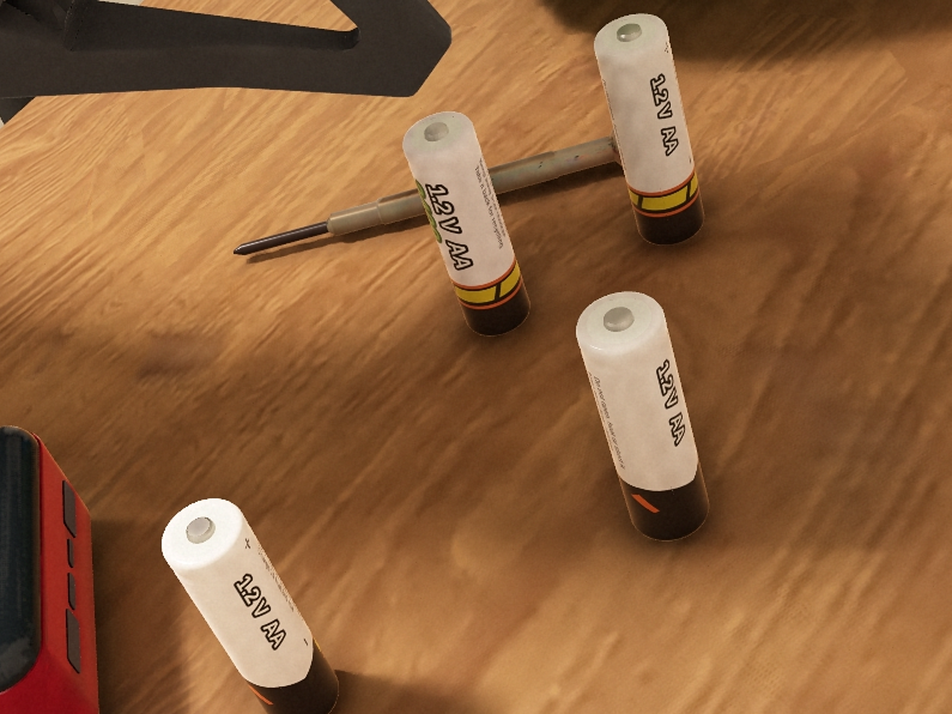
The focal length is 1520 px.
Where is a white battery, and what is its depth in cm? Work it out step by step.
Pixel: (643, 78)
Opposite edges: (615, 136), (686, 122)
Size in the image = sqrt((686 - 615)^2 + (136 - 122)^2) = 72 px
Real size: about 1.4 cm
Distance from the camera = focal length * real size / size in the image = 1520 * 1.4 / 72 = 29.6 cm
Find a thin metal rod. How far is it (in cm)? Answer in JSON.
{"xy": [541, 170], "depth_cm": 34.6}
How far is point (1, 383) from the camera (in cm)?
37.0
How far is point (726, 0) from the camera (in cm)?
37.7
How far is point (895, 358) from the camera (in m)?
0.284
